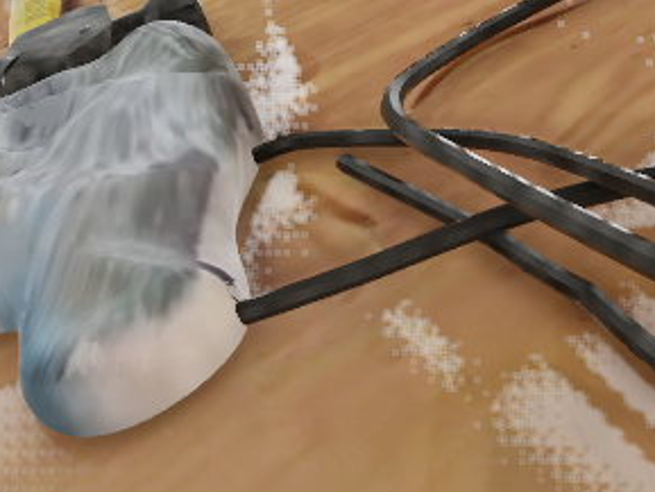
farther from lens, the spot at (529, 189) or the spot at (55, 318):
the spot at (55, 318)
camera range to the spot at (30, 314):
0.343 m
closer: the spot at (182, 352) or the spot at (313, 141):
the spot at (182, 352)
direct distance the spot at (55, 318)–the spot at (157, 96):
0.101 m
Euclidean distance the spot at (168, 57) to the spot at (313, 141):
0.072 m
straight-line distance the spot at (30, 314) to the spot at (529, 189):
0.152 m
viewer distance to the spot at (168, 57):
0.433 m
